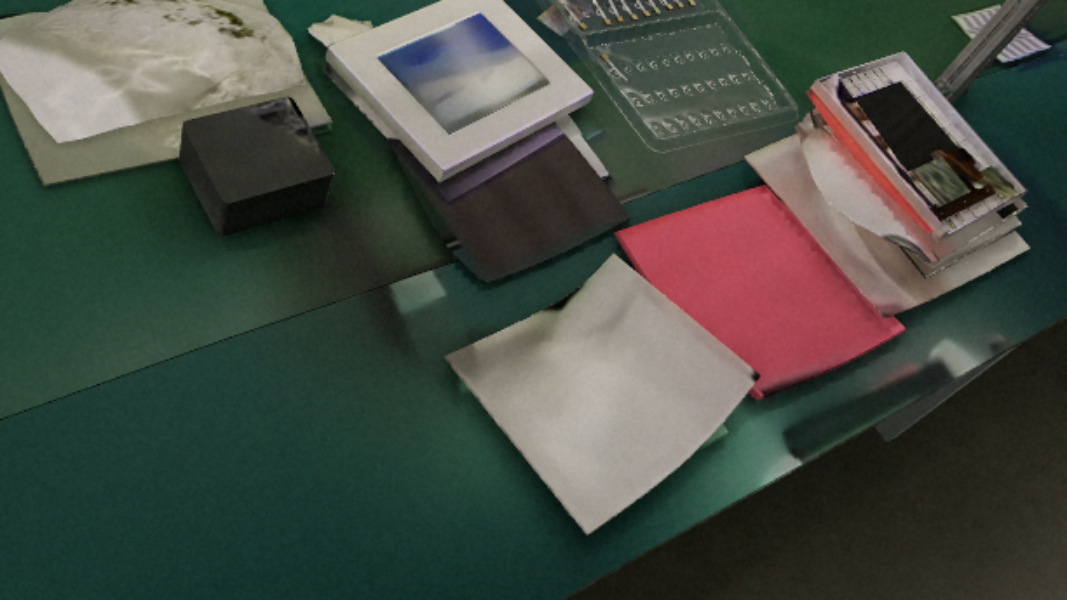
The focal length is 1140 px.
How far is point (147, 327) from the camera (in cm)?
130.9
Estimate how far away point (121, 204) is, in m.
1.385
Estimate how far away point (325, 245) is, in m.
1.445
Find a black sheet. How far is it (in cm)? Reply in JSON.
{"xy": [478, 222], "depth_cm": 152.1}
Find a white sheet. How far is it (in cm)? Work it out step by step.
Pixel: (616, 349)
Opposite edges: (552, 305), (681, 464)
Apparent size = sqrt((681 - 552)^2 + (464 - 305)^2) = 205 px
Actual size: about 25.9 cm
Distance = focal length * actual size / apparent size = 1140 * 25.9 / 205 = 144.0 cm
